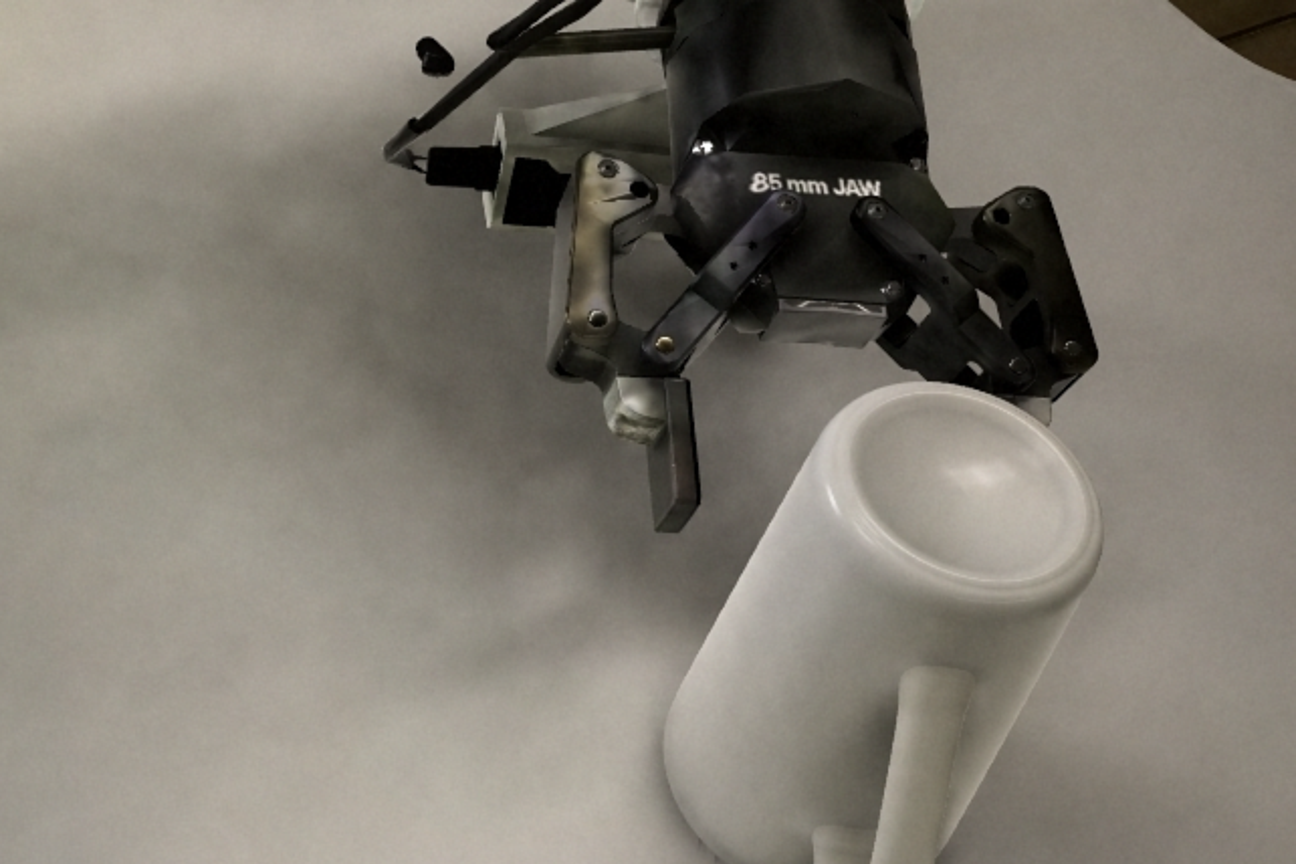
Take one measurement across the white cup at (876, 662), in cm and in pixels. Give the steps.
True span ≈ 7.5 cm
Endpoints: (730, 591), (1011, 728)
Span in the image = √((1011 - 730)² + (728 - 591)²) = 313 px
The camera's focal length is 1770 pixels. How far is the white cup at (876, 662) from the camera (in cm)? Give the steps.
Distance from the camera = focal length · true span / span in the image = 1770 · 7.5 / 313 = 42.4 cm
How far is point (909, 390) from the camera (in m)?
0.420
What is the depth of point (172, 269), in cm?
58.8
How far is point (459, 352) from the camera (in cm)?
58.5
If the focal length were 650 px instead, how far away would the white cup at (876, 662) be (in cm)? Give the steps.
Distance from the camera = focal length · true span / span in the image = 650 · 7.5 / 313 = 15.6 cm
